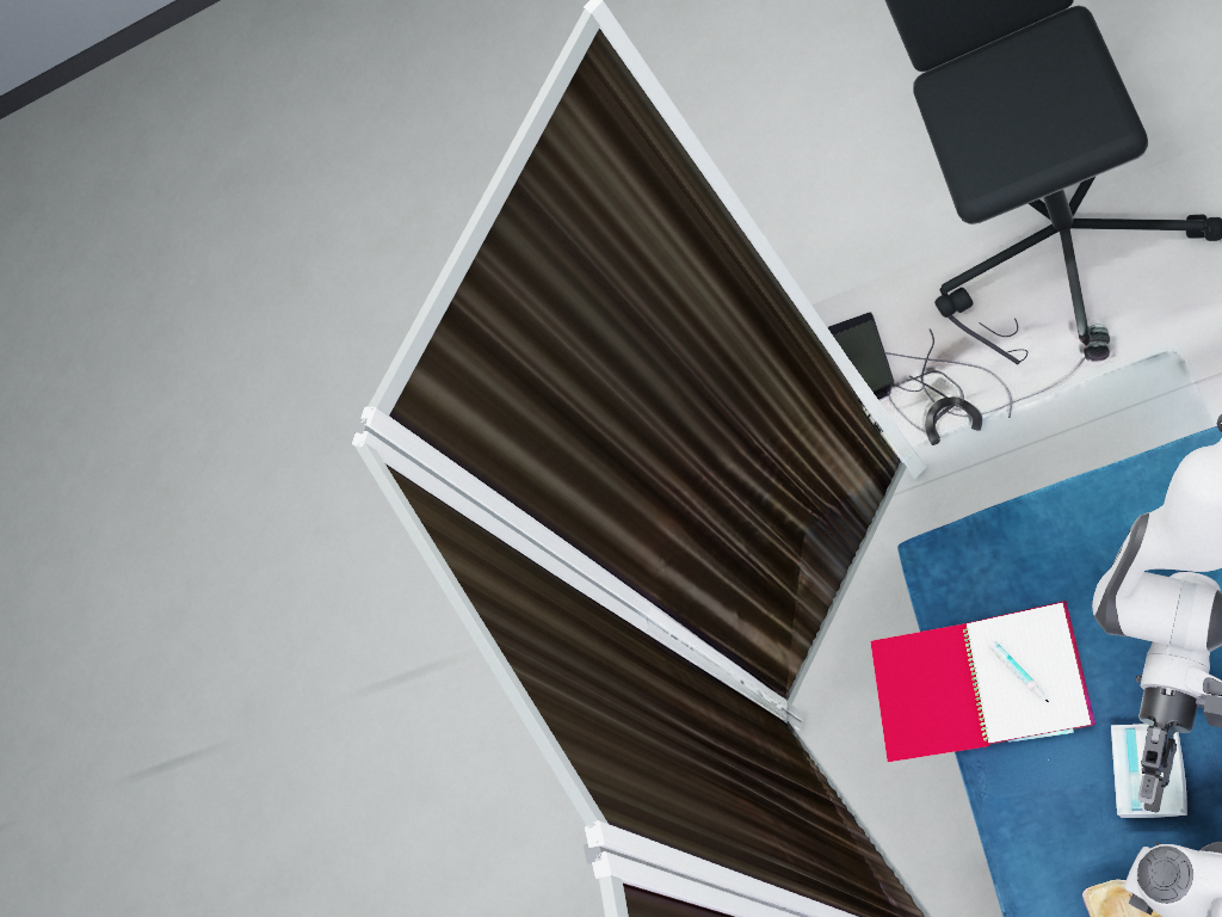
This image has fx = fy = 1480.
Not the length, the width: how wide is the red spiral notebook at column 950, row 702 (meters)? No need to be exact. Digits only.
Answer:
0.2
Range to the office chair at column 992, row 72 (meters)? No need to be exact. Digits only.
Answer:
3.2
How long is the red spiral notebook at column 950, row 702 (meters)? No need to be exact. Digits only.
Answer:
0.3
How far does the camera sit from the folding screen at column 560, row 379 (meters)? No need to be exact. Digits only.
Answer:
2.2
